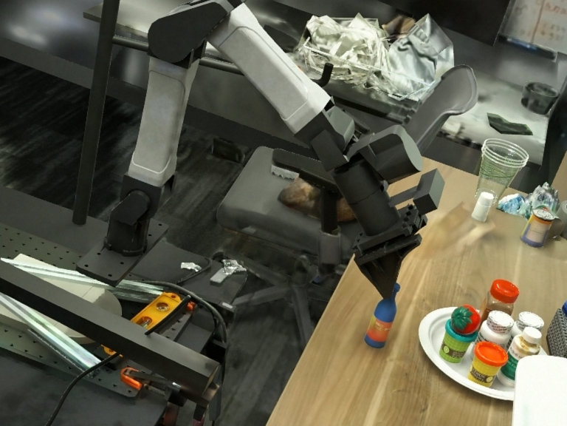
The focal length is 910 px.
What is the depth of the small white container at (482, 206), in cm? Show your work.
True size ≈ 6.1 cm
Endpoints: (477, 220), (488, 193)
Apparent size = √((488 − 477)² + (220 − 193)²) = 29 px
Distance from the camera = focal length × true size ÷ apparent size = 910 × 6.1 ÷ 29 = 191.4 cm
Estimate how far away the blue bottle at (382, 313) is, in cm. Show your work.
True size ≈ 3.2 cm
Endpoints: (374, 311), (394, 318)
Apparent size = √((394 − 374)² + (318 − 311)²) = 21 px
Distance from the camera = focal length × true size ÷ apparent size = 910 × 3.2 ÷ 21 = 138.7 cm
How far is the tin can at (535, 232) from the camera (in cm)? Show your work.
True size ≈ 8.0 cm
Endpoints: (529, 246), (546, 210)
Apparent size = √((546 − 529)² + (246 − 210)²) = 40 px
Distance from the camera = focal length × true size ÷ apparent size = 910 × 8.0 ÷ 40 = 182.0 cm
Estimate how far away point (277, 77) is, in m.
1.24
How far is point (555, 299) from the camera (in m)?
1.65
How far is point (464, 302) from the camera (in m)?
1.56
